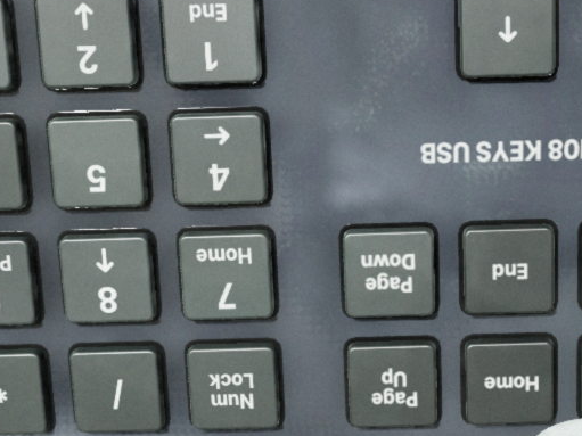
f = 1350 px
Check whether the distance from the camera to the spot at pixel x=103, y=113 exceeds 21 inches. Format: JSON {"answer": false}
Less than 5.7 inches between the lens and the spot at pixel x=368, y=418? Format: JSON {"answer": false}
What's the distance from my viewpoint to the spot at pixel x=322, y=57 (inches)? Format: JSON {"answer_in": 8.4}
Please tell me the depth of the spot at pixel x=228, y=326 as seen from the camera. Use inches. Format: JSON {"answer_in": 8.8}
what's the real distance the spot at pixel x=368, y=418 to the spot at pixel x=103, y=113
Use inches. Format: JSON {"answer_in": 2.6}
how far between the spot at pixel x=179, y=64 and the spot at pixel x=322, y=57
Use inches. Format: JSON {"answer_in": 0.9}
